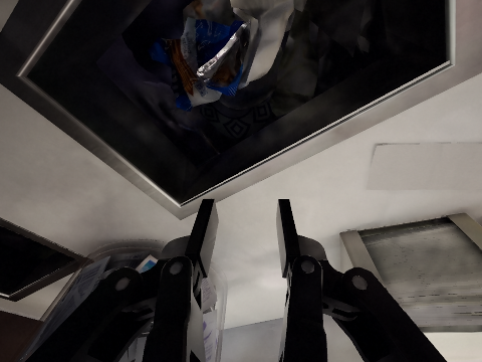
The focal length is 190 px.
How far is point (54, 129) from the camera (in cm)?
16.1
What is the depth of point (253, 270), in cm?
30.7
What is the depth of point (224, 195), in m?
0.205
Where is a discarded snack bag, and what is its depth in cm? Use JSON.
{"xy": [220, 59], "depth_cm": 26.0}
